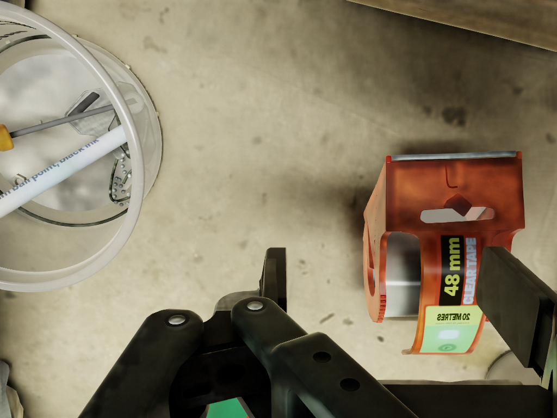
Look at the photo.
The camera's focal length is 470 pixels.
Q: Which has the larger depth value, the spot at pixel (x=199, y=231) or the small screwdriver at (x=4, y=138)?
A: the spot at pixel (x=199, y=231)
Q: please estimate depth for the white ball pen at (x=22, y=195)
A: 20.9cm
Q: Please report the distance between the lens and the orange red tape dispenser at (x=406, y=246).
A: 22.7cm
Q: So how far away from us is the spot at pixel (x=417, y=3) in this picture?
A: 20.8cm
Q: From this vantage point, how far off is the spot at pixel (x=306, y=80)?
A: 23.6cm
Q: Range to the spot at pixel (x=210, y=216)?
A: 26.2cm
